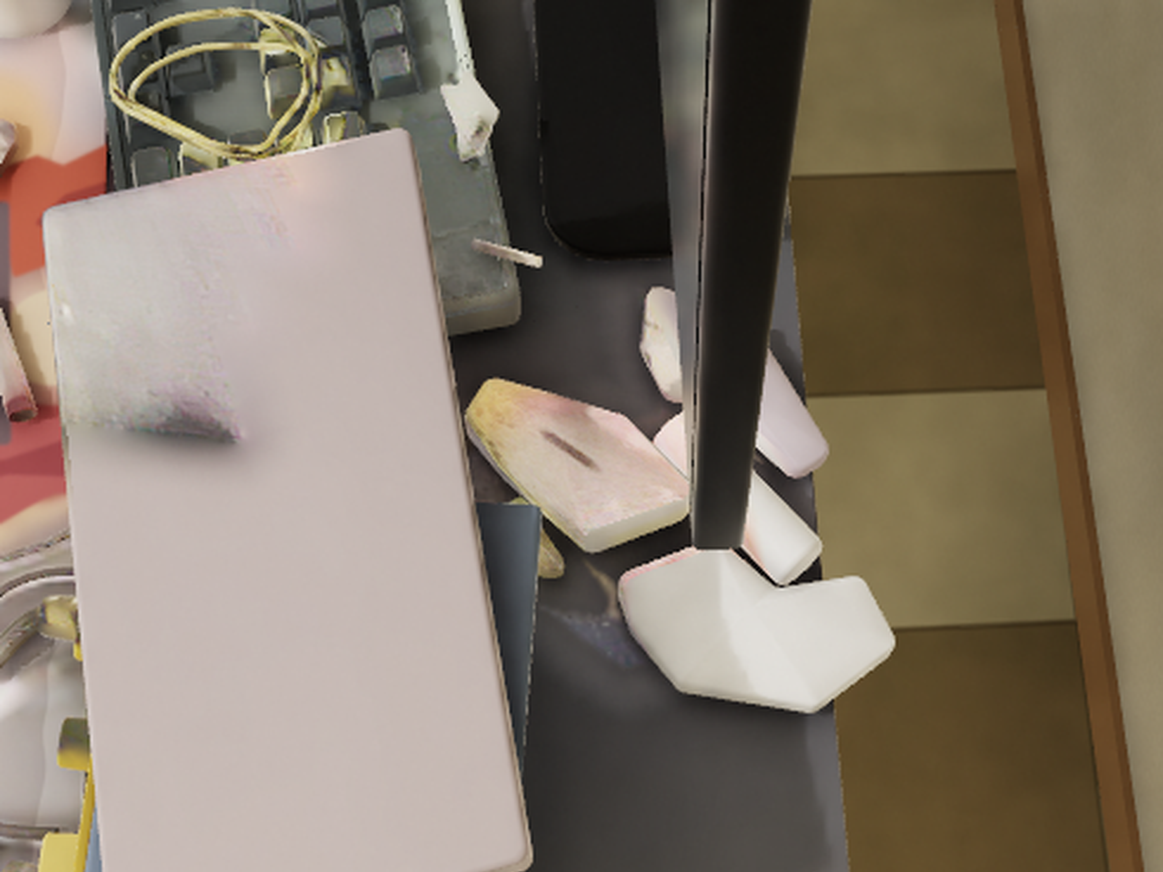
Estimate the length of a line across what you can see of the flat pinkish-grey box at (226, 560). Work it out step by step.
Physical span ~ 13.0 cm
Edge pixels: (76, 585), (478, 519)
Span in the image = sqrt((478 - 76)**2 + (585 - 519)**2) = 407 px
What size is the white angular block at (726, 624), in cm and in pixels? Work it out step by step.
Physical span ~ 10.4 cm
Edge pixels: (623, 608), (892, 651)
Span in the image = sqrt((892 - 623)**2 + (651 - 608)**2) = 272 px
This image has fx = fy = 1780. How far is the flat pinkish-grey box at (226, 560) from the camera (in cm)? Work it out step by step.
Distance from the camera = focal length * physical span / span in the image = 1780 * 13.0 / 407 = 56.9 cm
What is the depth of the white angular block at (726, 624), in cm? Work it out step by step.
Distance from the camera = focal length * physical span / span in the image = 1780 * 10.4 / 272 = 68.1 cm
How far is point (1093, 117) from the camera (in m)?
1.379
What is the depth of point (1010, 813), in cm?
143.7
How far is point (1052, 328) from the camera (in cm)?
151.4
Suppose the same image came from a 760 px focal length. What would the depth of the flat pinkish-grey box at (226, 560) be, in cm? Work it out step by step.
Distance from the camera = focal length * physical span / span in the image = 760 * 13.0 / 407 = 24.3 cm
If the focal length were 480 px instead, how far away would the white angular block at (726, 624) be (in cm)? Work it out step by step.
Distance from the camera = focal length * physical span / span in the image = 480 * 10.4 / 272 = 18.4 cm
